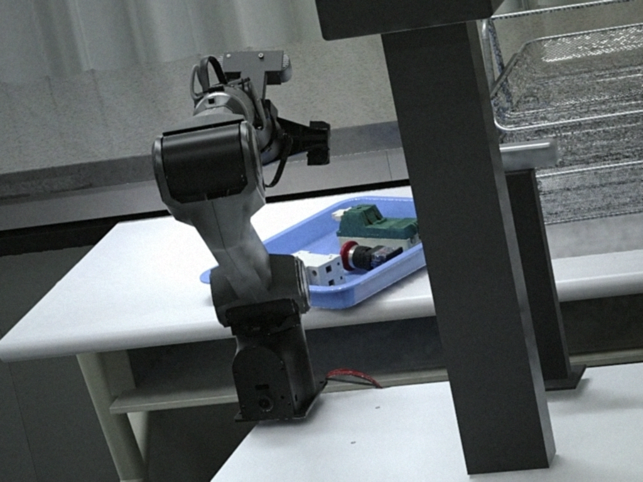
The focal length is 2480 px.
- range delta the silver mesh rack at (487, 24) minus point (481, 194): 0.78 m
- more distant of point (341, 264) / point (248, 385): point (341, 264)
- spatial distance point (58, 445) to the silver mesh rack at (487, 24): 1.02 m
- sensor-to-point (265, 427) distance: 2.61 m
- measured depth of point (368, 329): 3.23 m
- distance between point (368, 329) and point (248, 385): 0.66 m
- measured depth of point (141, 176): 3.47 m
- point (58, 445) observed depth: 3.66 m
